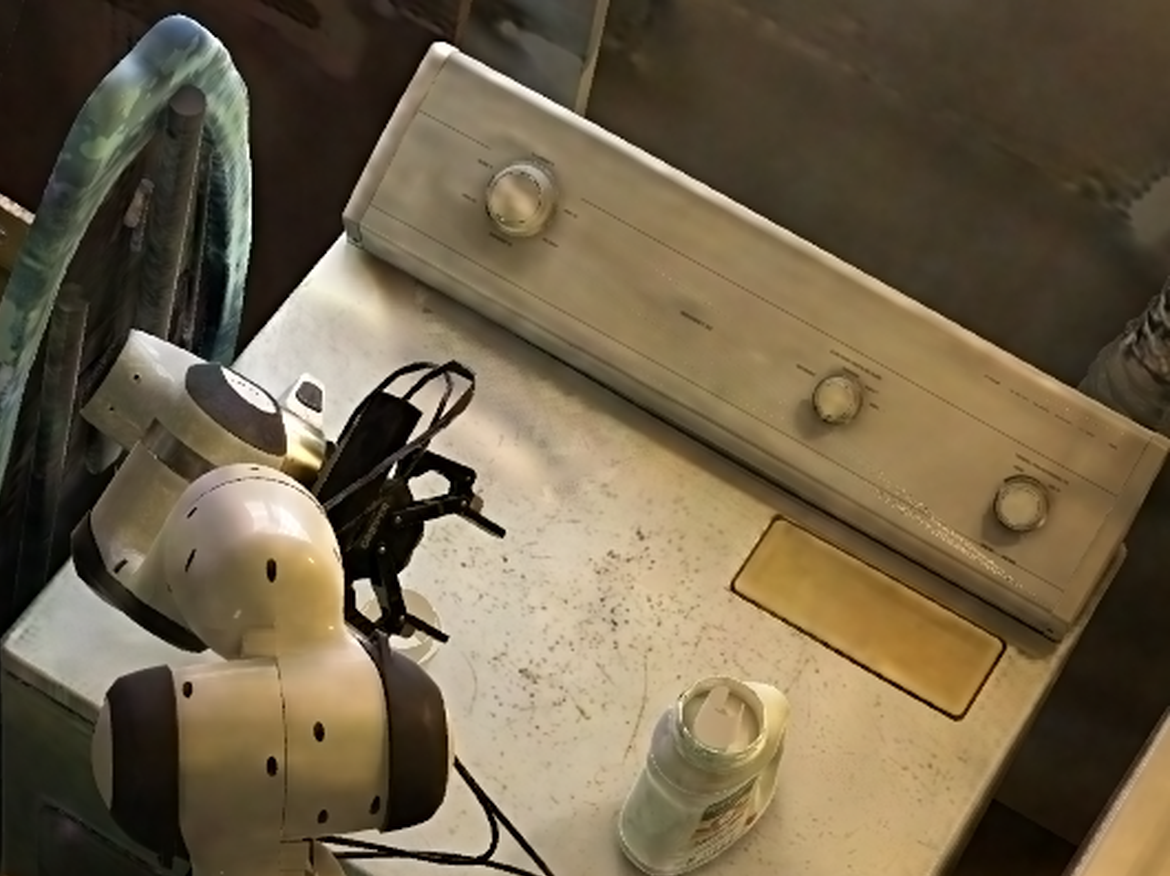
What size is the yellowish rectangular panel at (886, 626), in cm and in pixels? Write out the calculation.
Real size ≈ 22.1 cm
Edges: (755, 551), (982, 681)
Apparent size = √((982 − 755)² + (681 − 551)²) = 262 px
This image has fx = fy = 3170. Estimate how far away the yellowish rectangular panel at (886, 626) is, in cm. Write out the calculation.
Distance from the camera = focal length × real size ÷ apparent size = 3170 × 22.1 ÷ 262 = 267.4 cm
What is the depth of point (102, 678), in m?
2.579
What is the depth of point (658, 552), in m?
2.711
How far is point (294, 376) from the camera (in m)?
2.757
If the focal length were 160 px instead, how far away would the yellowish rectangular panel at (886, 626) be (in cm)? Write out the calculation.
Distance from the camera = focal length × real size ÷ apparent size = 160 × 22.1 ÷ 262 = 13.5 cm
